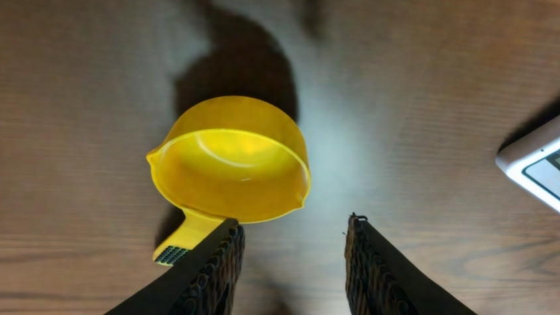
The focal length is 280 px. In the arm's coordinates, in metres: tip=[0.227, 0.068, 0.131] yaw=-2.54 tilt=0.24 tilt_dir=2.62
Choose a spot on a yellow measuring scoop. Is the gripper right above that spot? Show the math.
Yellow measuring scoop: at (260, 180)
Going straight down, the gripper lands at: (285, 138)
Offset right in the picture: about -0.014 m
Offset up in the picture: about -0.028 m
Picture right, in the arm's axes = (cos(yaw), sin(yaw)) = (cos(-2.54), sin(-2.54)) = (-0.824, -0.566)
Picture up, in the arm's axes = (-sin(yaw), cos(yaw)) = (0.566, -0.824)
Move = offset right * picture right + offset up * picture up = -0.014 * (-0.824, -0.566) + (-0.028) * (0.566, -0.824) = (-0.004, 0.031) m
Goal = tip + move = (0.227, 0.068) + (-0.004, 0.031) = (0.223, 0.099) m
Length of the move = sqrt((-0.004)^2 + 0.031^2) = 0.031 m
Lined up (within 0.02 m)? 0.031 >= 0.02, so no
